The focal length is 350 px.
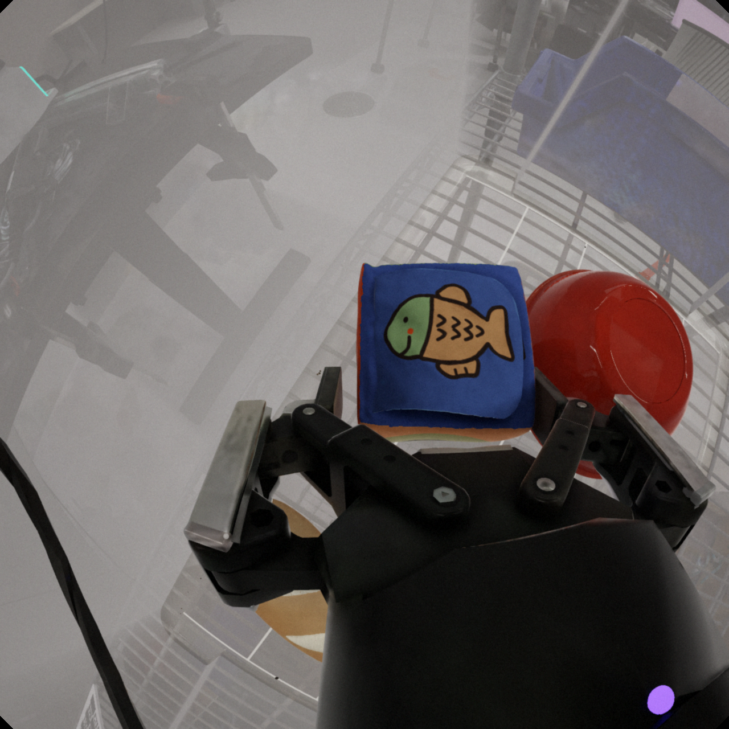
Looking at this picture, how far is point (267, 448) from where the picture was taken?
109 mm

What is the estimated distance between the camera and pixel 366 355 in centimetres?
14.5

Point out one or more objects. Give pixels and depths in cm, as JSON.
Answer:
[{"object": "colourful cube toy", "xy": [416, 354], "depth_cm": 13.1}]

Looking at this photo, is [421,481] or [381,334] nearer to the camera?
[421,481]

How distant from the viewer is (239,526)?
65mm

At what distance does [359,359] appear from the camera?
0.484ft

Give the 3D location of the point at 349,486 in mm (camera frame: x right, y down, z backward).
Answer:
(-4, 36, -98)

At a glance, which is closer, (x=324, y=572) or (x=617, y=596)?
(x=617, y=596)

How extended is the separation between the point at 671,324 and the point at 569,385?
9.1cm

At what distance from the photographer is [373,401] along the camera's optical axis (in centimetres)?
13.9

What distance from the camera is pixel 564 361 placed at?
180mm

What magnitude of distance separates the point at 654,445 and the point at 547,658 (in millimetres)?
94

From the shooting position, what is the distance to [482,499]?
7.8cm

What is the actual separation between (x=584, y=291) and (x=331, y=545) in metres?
0.204

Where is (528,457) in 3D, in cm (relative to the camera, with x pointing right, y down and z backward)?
(4.9, 2.8, -9.3)

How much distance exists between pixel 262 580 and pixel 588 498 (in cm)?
8.4

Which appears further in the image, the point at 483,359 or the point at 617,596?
the point at 483,359

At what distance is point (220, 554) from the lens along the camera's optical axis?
0.061m
